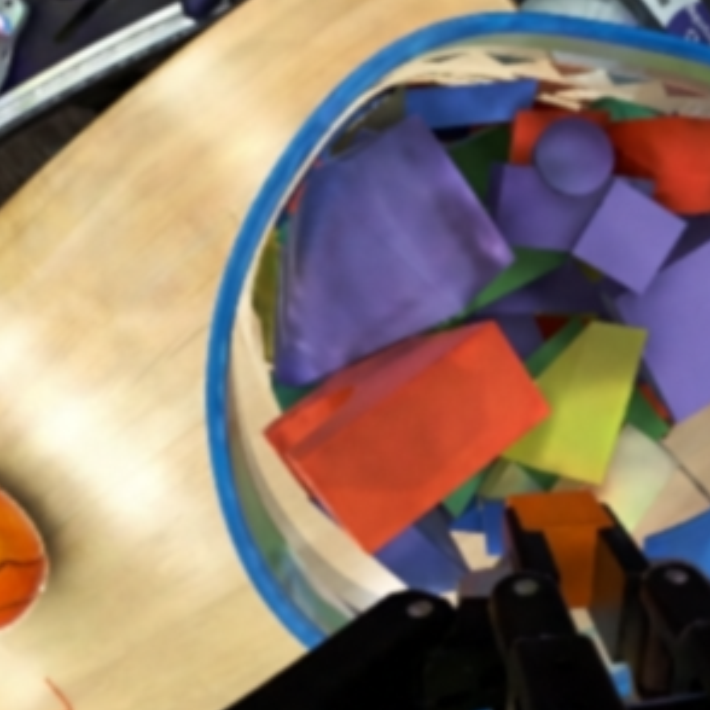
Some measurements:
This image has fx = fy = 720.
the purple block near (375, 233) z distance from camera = 27 centimeters
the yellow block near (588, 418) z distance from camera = 30 centimeters
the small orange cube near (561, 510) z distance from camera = 15 centimeters
